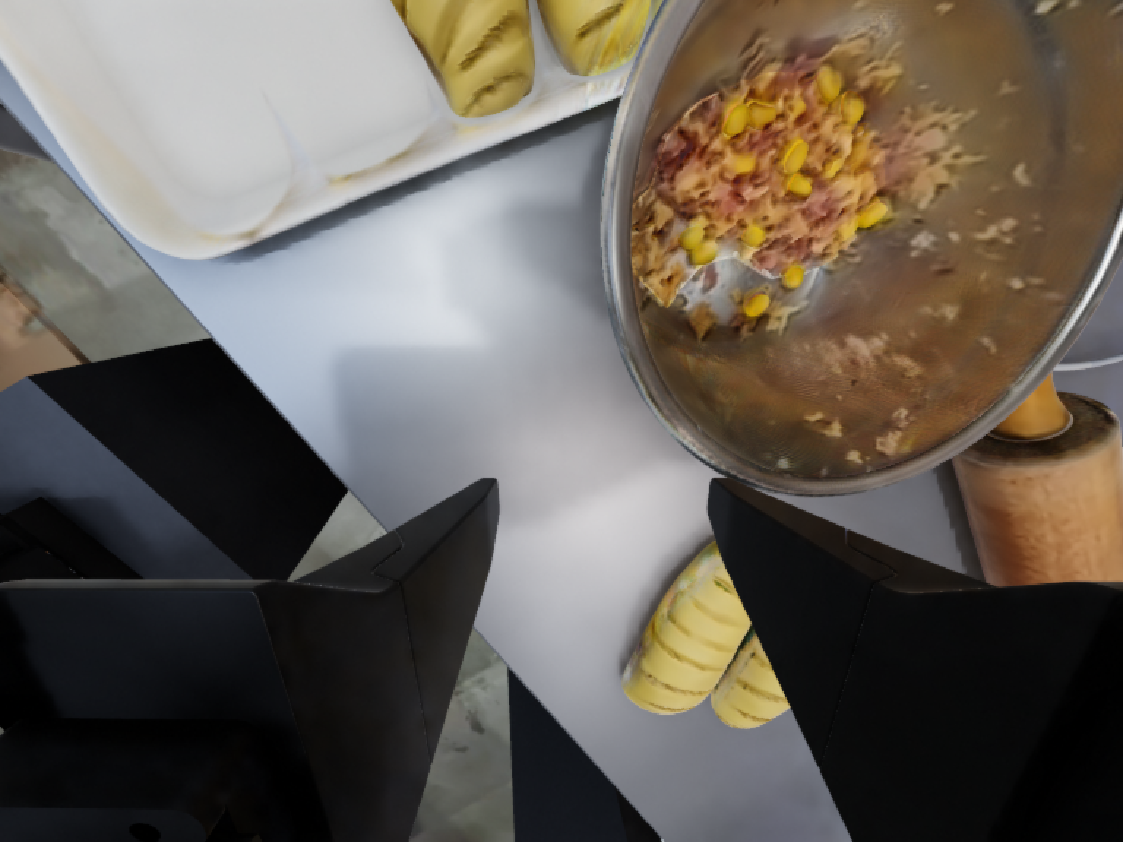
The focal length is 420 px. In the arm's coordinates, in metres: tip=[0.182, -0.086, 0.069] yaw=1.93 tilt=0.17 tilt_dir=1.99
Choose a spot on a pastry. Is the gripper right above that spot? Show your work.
Pastry: pixel (670, 679)
Where the gripper would land: (550, 394)
Offset right in the picture ≈ 0.061 m
Offset up in the picture ≈ -0.157 m
Picture right, in the arm's axes = (cos(yaw), sin(yaw)) = (cos(1.93), sin(1.93)) = (-0.352, 0.936)
Picture up, in the arm's axes = (-sin(yaw), cos(yaw)) = (-0.936, -0.352)
Move = offset right × picture right + offset up × picture up = 0.061 × (-0.352, 0.936) + (-0.157) × (-0.936, -0.352) = (0.125, 0.112) m
New position = tip + move = (0.182, -0.086) + (0.125, 0.112) = (0.307, 0.026) m
Distance to move = √(0.125² + 0.112²) = 0.168 m
Lined up (within 0.02 m)? 0.168 ≥ 0.02, so no
